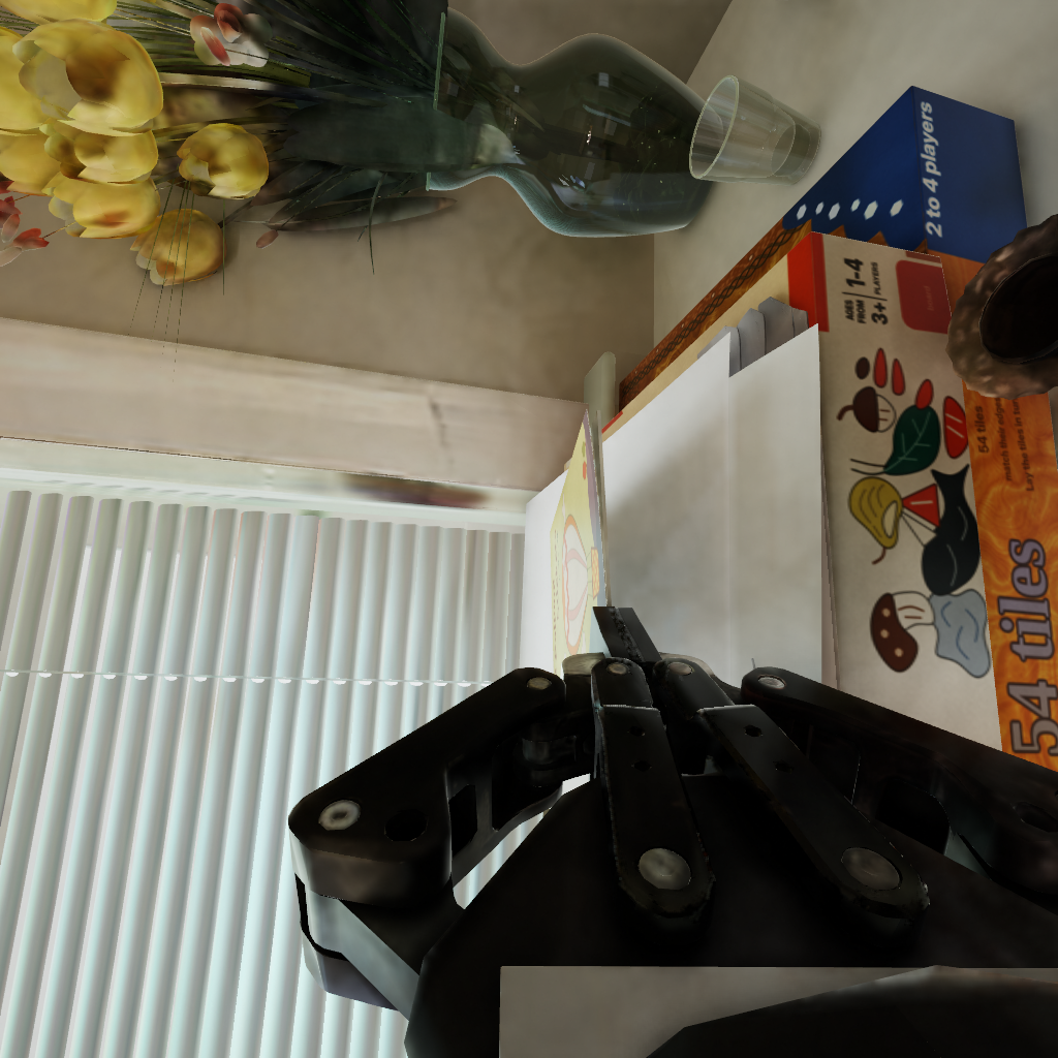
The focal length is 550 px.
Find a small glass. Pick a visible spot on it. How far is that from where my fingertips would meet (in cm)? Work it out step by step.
Where the fingertips would meet: pixel (611, 639), depth ≈ 16.9 cm
Small glass: pixel (742, 114), depth ≈ 30.4 cm
Forward = object depth - fingertip depth = 30.4 - 16.9 = 13.5 cm
Right of the fingertips ≈ 9.3 cm
Down from the fingertips ≈ -26.4 cm
Straight-line distance = sqrt(forward^2 + right^2 + down^2) = sqrt(13.5^2 + 9.3^2 + (-26.4)^2) = 31.1 cm
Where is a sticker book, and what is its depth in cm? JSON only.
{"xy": [571, 626], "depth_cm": 23.7}
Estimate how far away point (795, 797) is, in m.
0.078
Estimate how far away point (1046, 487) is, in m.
0.190
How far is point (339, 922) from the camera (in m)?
0.076
